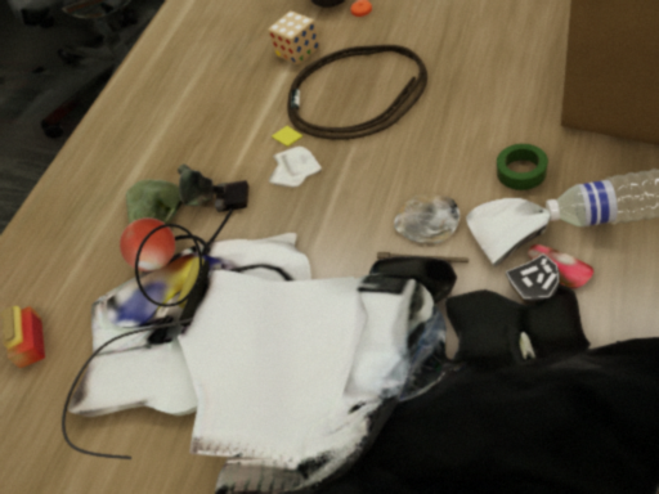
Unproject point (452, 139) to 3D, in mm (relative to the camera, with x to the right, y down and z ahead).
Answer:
(176, -154, 993)

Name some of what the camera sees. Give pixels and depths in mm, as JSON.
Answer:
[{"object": "green tape roll", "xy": [511, 178], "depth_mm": 901}, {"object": "clear plastic bottle", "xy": [577, 211], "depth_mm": 821}]

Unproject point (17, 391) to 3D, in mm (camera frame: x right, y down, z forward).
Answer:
(-395, 183, 877)

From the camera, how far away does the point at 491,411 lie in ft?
2.177

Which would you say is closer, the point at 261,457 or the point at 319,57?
the point at 261,457

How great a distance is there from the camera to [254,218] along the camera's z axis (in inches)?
38.48

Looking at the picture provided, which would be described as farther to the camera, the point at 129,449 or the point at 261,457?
the point at 129,449

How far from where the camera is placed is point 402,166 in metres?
0.981

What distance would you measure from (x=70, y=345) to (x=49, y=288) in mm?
111

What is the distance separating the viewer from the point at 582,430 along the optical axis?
621 millimetres

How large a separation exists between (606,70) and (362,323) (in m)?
0.444

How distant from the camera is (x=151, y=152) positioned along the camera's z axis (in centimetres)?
110.7

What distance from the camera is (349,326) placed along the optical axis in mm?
767

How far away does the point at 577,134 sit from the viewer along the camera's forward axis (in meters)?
0.953

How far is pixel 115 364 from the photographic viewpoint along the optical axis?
85.8cm

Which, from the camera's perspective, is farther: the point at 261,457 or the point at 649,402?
the point at 261,457

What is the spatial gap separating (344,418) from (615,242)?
0.406m

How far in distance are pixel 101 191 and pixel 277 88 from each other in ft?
1.076
